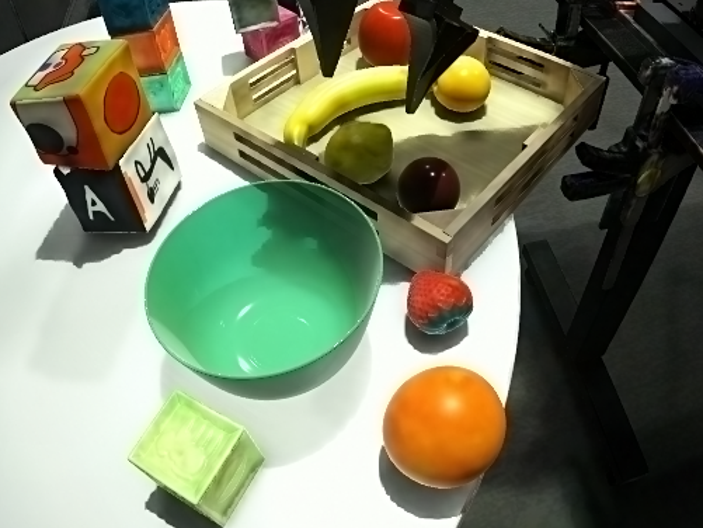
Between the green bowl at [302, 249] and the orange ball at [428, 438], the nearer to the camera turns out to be the orange ball.
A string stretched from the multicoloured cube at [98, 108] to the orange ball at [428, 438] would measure 327 mm.
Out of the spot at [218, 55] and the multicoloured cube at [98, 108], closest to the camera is the multicoloured cube at [98, 108].
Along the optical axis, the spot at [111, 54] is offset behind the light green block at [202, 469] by 94 mm.
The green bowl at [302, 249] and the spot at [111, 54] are 216 mm apart.
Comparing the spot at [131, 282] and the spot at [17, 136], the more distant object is the spot at [17, 136].
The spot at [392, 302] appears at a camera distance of 418 mm.
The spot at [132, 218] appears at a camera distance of 458 mm.
